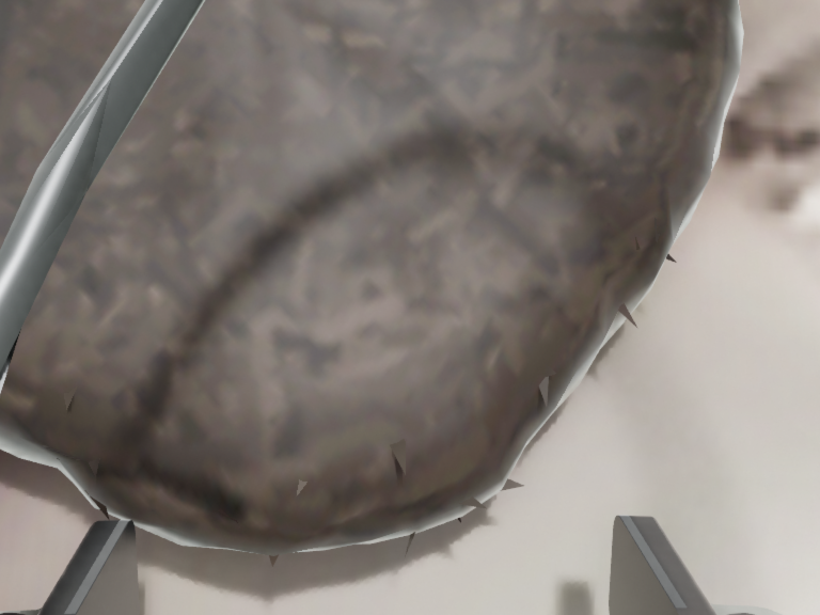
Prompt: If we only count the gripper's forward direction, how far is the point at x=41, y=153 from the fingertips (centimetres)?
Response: around 1.0 cm

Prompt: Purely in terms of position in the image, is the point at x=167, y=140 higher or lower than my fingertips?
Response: higher

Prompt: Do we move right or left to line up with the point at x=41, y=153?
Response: left

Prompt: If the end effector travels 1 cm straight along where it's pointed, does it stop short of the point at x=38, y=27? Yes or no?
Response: yes

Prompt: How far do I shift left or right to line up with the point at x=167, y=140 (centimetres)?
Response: left by 4.0 cm

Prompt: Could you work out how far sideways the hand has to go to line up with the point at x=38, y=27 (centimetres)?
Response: left by 6.6 cm

